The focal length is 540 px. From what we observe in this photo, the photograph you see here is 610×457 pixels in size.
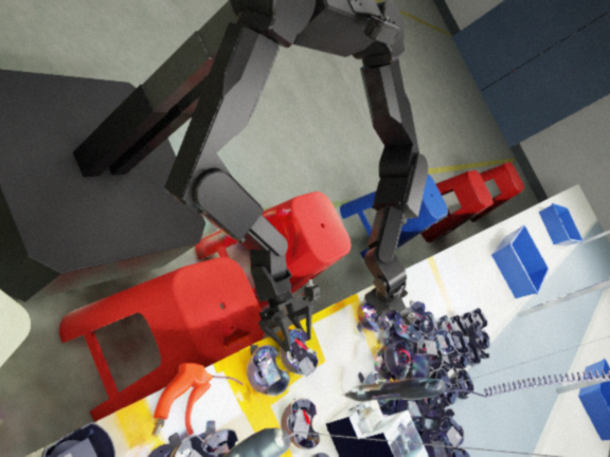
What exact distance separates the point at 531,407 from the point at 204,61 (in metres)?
1.773

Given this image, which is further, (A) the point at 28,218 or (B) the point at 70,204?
(B) the point at 70,204

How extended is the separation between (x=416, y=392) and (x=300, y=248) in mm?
918

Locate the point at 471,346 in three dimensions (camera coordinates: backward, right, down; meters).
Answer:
(-1.892, 0.589, 0.417)

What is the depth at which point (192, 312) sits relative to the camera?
4.534 feet

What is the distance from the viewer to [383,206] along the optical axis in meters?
1.402

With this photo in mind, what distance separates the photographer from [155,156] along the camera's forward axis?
182.2cm

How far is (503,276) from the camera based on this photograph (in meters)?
2.498

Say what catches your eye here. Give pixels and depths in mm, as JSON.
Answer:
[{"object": "dark housing", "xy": [309, 367], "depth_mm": 1197}, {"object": "hanging electric screwdriver", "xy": [433, 385], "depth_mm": 1025}, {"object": "orange-red air blow gun", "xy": [169, 394], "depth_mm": 951}]

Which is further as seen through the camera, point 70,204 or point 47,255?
point 70,204

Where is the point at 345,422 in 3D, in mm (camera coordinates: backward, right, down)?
(-1186, 90, 424)

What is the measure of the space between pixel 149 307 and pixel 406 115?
0.817 metres

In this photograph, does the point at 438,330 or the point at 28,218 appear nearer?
the point at 28,218

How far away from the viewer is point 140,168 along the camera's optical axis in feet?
5.745

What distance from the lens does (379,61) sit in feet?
4.252

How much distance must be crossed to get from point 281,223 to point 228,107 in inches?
38.09

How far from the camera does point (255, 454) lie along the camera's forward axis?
2.218ft

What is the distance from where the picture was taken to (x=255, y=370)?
1.136 metres
